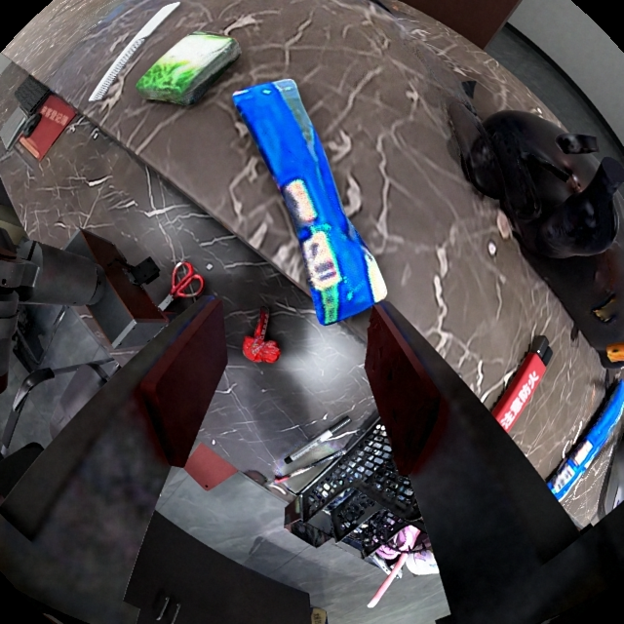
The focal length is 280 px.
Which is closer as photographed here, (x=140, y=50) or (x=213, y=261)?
(x=140, y=50)

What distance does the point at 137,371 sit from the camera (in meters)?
0.04

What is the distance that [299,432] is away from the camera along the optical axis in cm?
47.6

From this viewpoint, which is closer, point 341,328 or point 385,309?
point 385,309

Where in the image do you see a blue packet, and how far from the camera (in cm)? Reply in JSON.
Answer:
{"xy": [337, 293], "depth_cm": 14.5}

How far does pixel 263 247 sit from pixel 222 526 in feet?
5.47

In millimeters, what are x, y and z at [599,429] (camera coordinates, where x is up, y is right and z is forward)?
(-118, 289, 155)

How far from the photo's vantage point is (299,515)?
406 millimetres

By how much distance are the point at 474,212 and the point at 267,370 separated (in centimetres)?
40.4

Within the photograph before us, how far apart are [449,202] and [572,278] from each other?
4.48 inches

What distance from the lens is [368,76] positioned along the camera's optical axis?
0.547 ft

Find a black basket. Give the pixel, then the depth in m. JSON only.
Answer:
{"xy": [296, 510], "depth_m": 0.427}

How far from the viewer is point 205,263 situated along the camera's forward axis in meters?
0.48

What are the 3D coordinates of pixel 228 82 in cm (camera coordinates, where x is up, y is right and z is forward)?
(18.0, -6.5, 16.0)

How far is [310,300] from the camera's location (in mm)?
485

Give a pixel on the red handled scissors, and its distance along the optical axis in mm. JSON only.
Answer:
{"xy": [169, 300], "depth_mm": 463}

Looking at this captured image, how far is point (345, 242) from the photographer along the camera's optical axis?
0.468ft

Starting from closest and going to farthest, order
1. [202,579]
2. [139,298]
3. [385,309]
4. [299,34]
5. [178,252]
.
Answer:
[385,309]
[299,34]
[139,298]
[178,252]
[202,579]

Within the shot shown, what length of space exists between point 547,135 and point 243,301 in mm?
474

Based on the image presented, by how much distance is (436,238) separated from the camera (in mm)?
164
